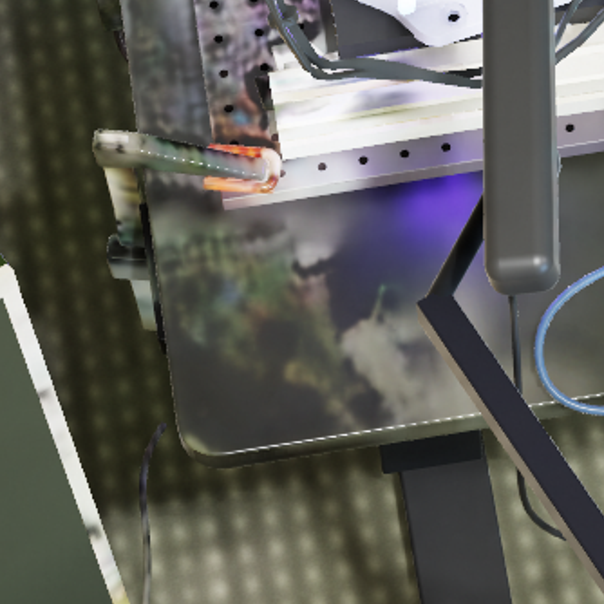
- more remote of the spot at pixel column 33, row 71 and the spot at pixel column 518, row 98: The spot at pixel column 33, row 71
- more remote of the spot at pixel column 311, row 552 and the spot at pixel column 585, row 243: The spot at pixel column 311, row 552
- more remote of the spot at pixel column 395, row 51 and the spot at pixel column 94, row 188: The spot at pixel column 94, row 188
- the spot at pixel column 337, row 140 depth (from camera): 2.08 metres
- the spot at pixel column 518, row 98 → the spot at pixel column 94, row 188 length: 1.34 metres
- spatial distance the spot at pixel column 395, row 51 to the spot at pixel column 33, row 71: 0.98 metres
